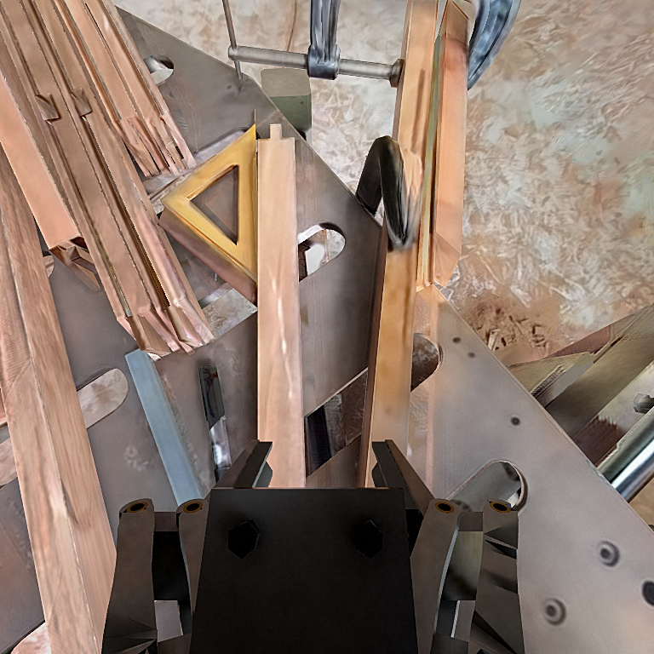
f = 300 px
More than 100 mm between the camera and the blue-grey ruler at [176, 466]? Return JSON.
Answer:
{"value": true}
Say the depth of point [29, 40]. (Unit: millimeters) Return JSON.
Answer:
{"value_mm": 310}
If I'm looking through this camera, how far away is point [157, 355]? (Unit: millimeters) Return JSON.
Answer:
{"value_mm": 271}
Kindly provide the distance between the light brown wooden strip at [275, 324] and the yellow triangle square at [235, 155]. (Unit: millimeters) Return JSON.
Answer:
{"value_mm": 197}
How much distance lies between the pen at [219, 425] and the blue-grey ruler at [176, 466], point to point? (Unit: millimeters) Return JSON.
Answer:
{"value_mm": 49}
What's the distance to the long wooden strip at [52, 112] from the camera position? (Unit: millimeters) Return JSON.
Answer:
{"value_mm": 312}
How far from the camera would you say the yellow triangle square at [235, 155] is? (Unit: millimeters) Return JSON.
Answer:
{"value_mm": 317}
